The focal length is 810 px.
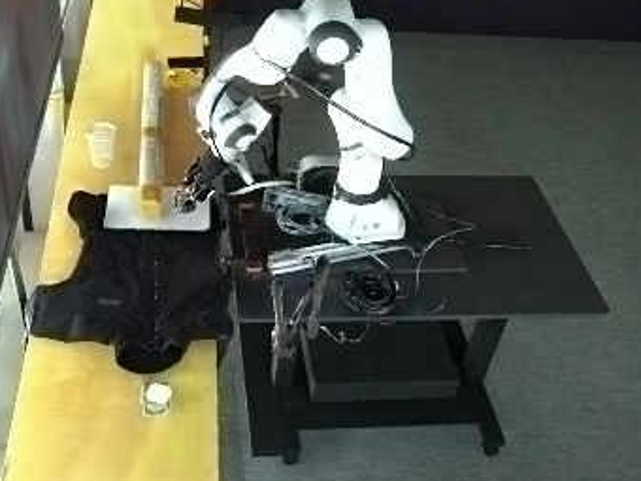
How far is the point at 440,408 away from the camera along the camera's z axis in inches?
106.85

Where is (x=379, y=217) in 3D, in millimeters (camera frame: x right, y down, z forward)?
(158, -63, 2214)

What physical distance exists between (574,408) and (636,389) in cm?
27.6

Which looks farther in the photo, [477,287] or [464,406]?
[464,406]

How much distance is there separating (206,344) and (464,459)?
1116mm

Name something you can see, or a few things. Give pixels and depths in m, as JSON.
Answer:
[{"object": "coiled black cable", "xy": [376, 304], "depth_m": 2.092}, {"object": "long roll", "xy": [147, 191], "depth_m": 2.294}, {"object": "black garment", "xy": [146, 310], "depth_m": 2.031}]

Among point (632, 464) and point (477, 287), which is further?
point (632, 464)

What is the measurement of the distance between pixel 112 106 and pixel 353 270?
43.26 inches

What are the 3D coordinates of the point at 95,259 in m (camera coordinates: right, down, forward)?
(-0.595, 0.050, 2.109)

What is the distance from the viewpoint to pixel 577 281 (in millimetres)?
2313

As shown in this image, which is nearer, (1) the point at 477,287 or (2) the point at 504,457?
(1) the point at 477,287

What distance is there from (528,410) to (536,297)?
2.601 ft

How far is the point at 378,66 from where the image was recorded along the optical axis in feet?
6.113

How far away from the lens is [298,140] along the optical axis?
393.8cm

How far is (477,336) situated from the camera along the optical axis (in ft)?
8.905

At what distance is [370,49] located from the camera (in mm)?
1828

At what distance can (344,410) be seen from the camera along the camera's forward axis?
2653 millimetres

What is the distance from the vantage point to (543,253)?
238.5 cm
